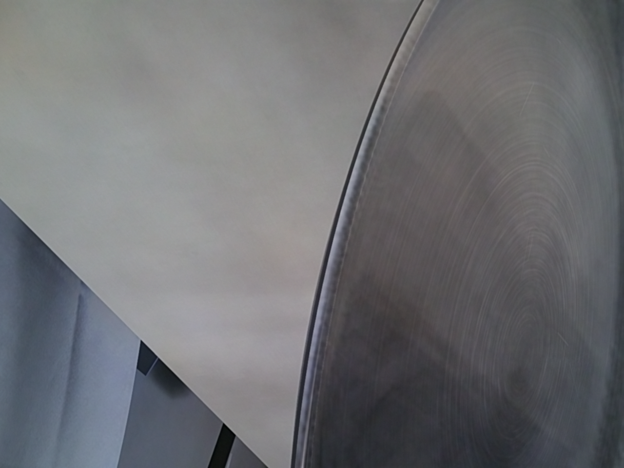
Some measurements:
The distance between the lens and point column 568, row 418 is 24.9 centimeters.
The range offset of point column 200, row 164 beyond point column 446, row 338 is 23.2 centimeters.
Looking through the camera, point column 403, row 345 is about 14.8 centimeters away.
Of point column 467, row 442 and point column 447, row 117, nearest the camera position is point column 447, row 117.
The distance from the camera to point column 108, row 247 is 49.5 centimeters.
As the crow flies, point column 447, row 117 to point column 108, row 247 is 38.8 centimeters.
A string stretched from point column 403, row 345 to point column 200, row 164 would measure 27.2 centimeters.
